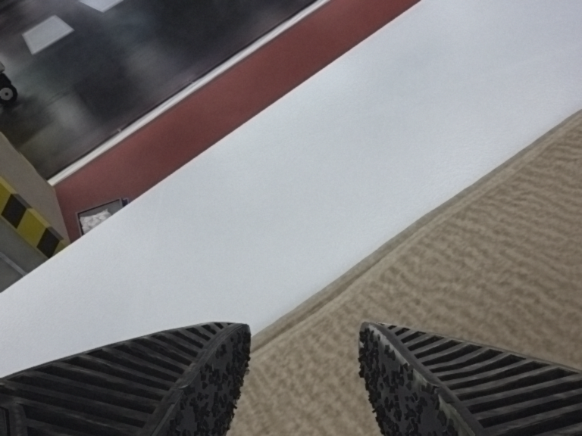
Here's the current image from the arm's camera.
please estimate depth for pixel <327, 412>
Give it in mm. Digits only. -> 236
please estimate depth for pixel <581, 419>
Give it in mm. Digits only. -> 58
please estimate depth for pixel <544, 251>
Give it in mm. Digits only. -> 250
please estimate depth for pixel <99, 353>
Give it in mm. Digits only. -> 79
